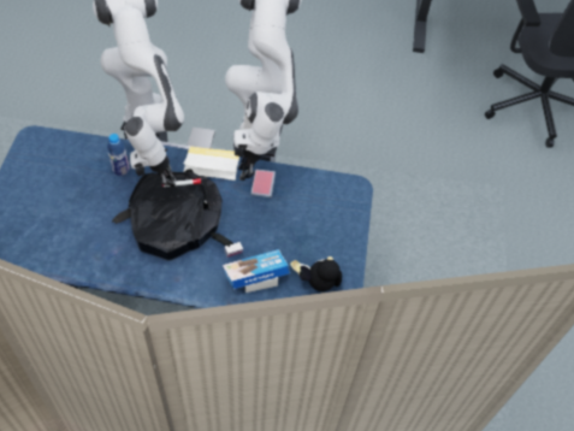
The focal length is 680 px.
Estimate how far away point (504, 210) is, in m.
3.569
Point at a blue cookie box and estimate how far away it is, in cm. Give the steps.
Position in the image: (256, 267)
Opposite edges: (227, 277), (285, 261)
Span in pixels = sqrt((285 - 227)^2 + (277 - 261)^2) = 60 px
Actual span ≈ 21.3 cm
Distance = focal length * actual span / span in pixels = 680 * 21.3 / 60 = 241.4 cm
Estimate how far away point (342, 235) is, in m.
2.587
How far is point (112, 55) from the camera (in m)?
2.588
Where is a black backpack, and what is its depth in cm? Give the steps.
Position in the image: (164, 235)
Opposite edges: (131, 224), (222, 201)
Span in pixels = sqrt((222 - 131)^2 + (224 - 201)^2) = 94 px
Actual span ≈ 36.2 cm
Distance = focal length * actual span / span in pixels = 680 * 36.2 / 94 = 261.9 cm
